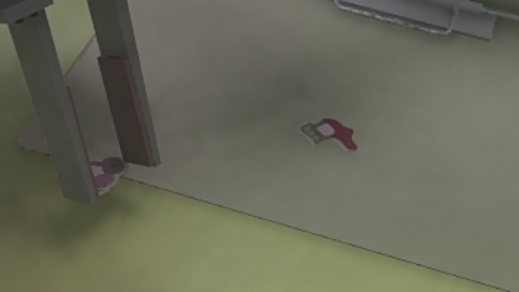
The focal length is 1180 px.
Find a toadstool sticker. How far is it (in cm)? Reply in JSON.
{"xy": [323, 131], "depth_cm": 63.6}
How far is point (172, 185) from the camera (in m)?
0.594
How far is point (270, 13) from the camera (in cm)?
71.6
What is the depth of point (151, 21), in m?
0.697
